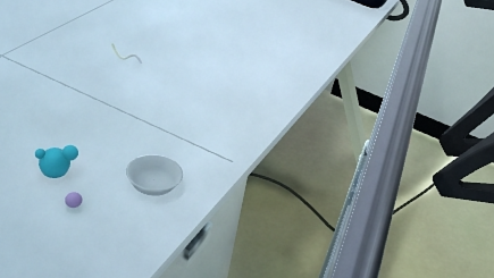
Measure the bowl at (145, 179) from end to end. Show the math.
Physical span ≈ 9.8 cm
Edges: (126, 175), (182, 175)
Apparent span = 182 − 126 = 56 px
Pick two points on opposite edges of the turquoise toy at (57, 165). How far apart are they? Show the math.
Physical span ≈ 5.1 cm
Edges: (56, 147), (59, 176)
Apparent span = √((59 − 56)² + (176 − 147)²) = 29 px
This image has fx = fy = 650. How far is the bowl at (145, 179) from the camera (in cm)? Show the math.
Depth = focal length × physical span ÷ apparent span = 650 × 9.8 ÷ 56 = 113.8 cm
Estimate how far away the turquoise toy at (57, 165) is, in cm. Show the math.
Depth = focal length × physical span ÷ apparent span = 650 × 5.1 ÷ 29 = 114.3 cm
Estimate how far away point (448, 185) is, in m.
0.378
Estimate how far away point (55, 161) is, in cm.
110.1
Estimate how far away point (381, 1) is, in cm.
199.4
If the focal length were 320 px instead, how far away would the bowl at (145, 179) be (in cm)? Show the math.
Depth = focal length × physical span ÷ apparent span = 320 × 9.8 ÷ 56 = 56.0 cm
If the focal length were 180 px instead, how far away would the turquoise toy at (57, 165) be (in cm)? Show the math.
Depth = focal length × physical span ÷ apparent span = 180 × 5.1 ÷ 29 = 31.7 cm
